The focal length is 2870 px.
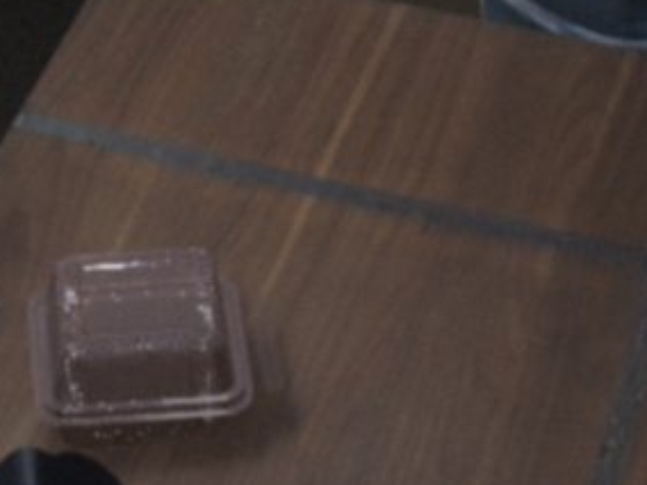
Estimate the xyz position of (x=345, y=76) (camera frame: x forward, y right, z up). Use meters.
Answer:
(2.053, 0.015, 0.119)

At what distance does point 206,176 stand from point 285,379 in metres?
0.20

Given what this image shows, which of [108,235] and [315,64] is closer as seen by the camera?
[108,235]

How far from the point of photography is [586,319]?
1870mm

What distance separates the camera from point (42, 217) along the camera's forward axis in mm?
1930

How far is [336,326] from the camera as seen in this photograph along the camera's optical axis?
1.86m

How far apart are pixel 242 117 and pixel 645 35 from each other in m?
1.19

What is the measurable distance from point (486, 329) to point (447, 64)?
27.6cm

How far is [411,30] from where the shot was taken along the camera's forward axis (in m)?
2.10

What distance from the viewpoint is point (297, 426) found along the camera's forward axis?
1.79 m

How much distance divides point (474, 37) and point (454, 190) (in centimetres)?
17.2

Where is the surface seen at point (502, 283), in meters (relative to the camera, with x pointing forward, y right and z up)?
(1.894, 0.117, -0.027)

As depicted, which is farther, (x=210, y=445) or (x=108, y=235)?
(x=108, y=235)

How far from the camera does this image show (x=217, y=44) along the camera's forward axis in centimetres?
207.7

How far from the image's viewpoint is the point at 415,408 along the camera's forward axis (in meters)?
1.80

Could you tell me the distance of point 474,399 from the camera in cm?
181.2
